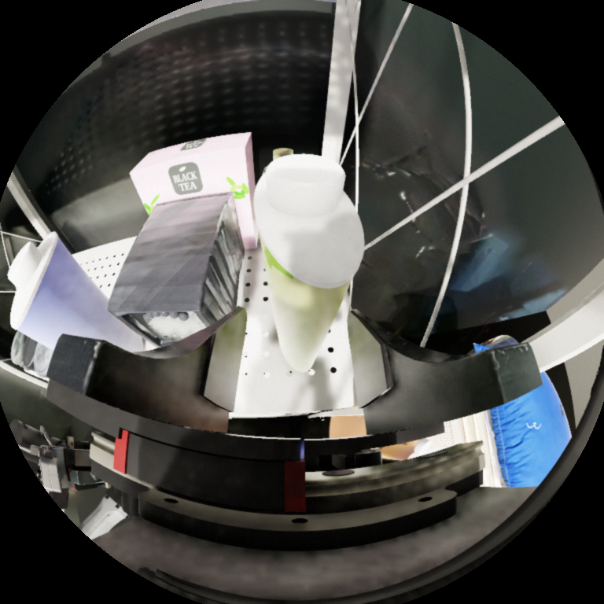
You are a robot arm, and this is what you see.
How far across, left or right, is the pink tea box near (163, 173) from the jaws? A rough figure will do.
17 centimetres left
The surface at (233, 284), relative to the gripper: left side or right side?
Left
The surface at (125, 308), left of the hand or right of it?
Left
What's the distance between the gripper's fingertips and the surface at (90, 301)? A rough figure will do.
21 centimetres
